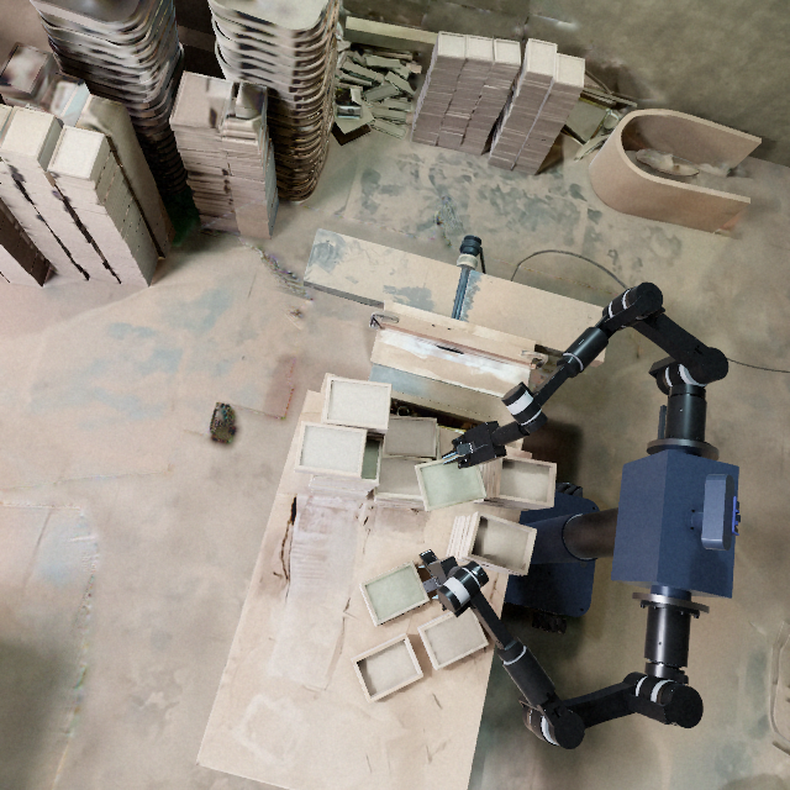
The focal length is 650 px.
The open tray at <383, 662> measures 0.6 feet across.
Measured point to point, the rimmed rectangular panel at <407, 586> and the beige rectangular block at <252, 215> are 6.0 feet apart.
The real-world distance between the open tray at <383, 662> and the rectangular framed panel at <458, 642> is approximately 0.8 feet.
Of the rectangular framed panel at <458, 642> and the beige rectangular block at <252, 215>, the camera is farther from the beige rectangular block.
